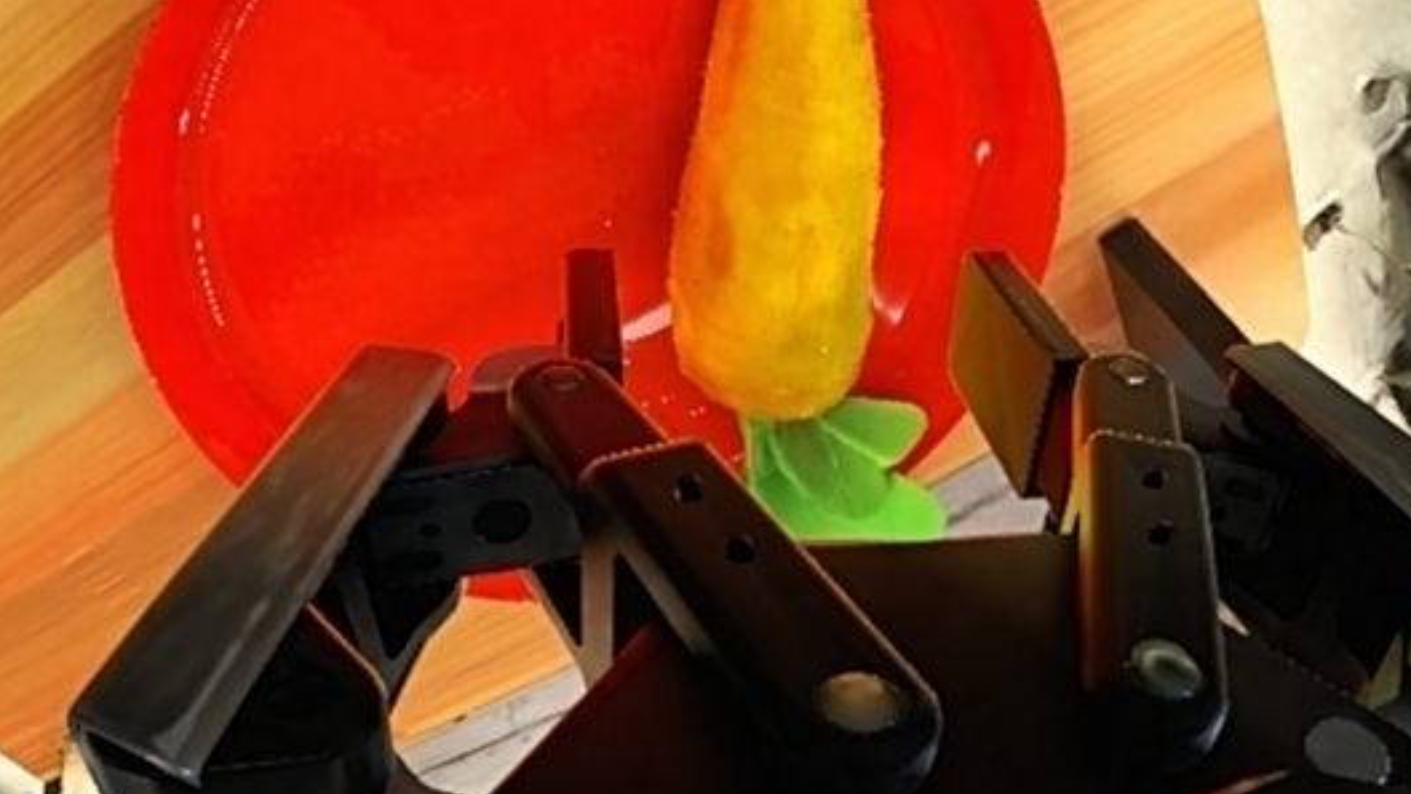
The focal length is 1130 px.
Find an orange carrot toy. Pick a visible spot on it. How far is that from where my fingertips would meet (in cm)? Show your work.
Where the fingertips would meet: at (783, 293), depth ~ 17.3 cm
Orange carrot toy: at (781, 311), depth ~ 19.0 cm
Ahead = object depth - fingertip depth = 19.0 - 17.3 = 1.7 cm
Right of the fingertips ~ 0.3 cm
Down from the fingertips ~ 0.2 cm
Straight-line distance = sqrt(ahead**2 + right**2 + down**2) = sqrt(1.7**2 + 0.3**2 + 0.2**2) = 1.7 cm
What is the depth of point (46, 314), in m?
0.217
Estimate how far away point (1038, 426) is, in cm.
13.6
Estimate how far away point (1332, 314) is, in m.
1.062
